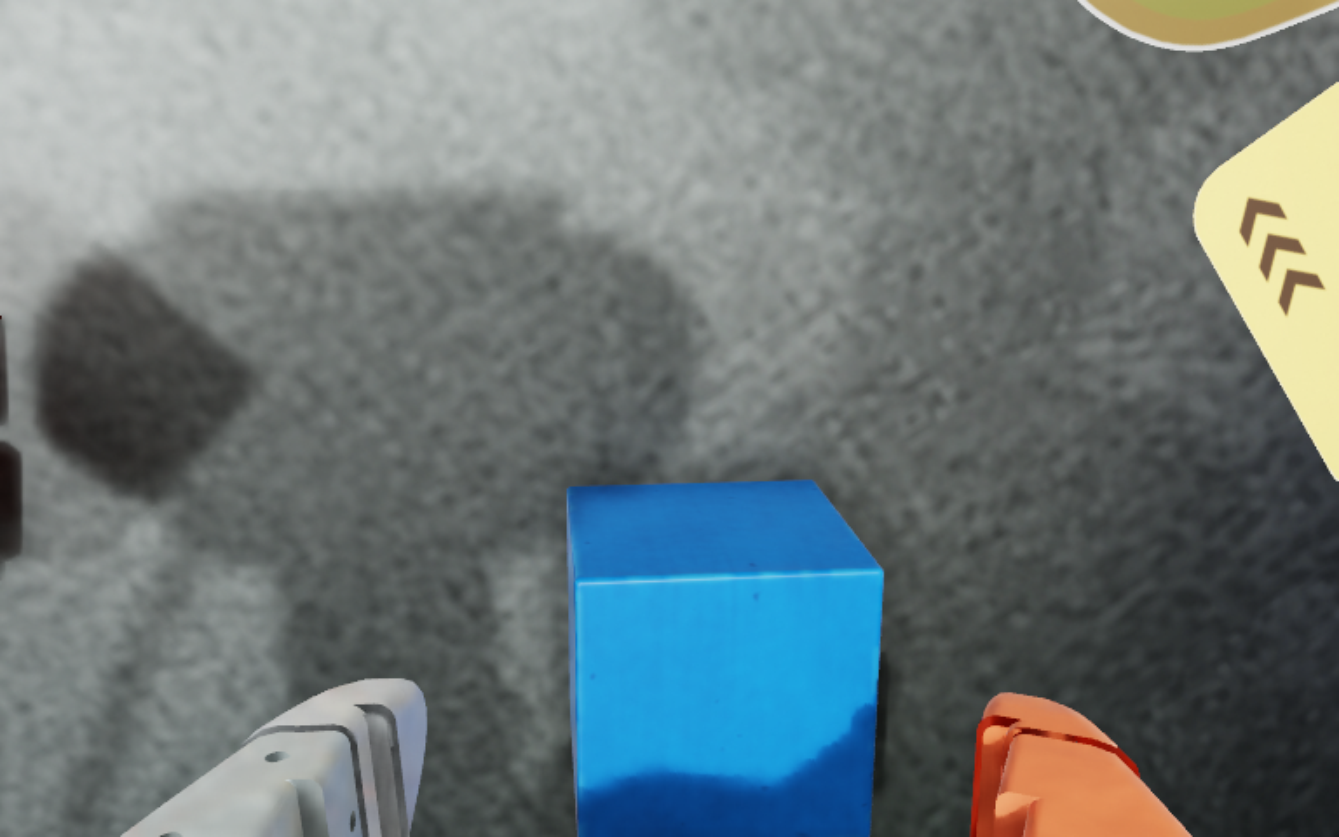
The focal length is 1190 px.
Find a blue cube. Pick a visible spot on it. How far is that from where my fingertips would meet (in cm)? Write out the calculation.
Where the fingertips would meet: pixel (585, 712), depth ≈ 9.7 cm
Blue cube: pixel (694, 642), depth ≈ 11.2 cm
Forward = object depth − fingertip depth = 11.2 − 9.7 = 1.5 cm
Right of the fingertips ≈ 0.9 cm
Down from the fingertips ≈ -0.3 cm
Straight-line distance = √(forward² + right² + down²) = √(1.5² + 0.9² + (-0.3)²) = 1.8 cm
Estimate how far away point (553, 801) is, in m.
0.147
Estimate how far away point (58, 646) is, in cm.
13.6
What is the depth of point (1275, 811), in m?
0.159
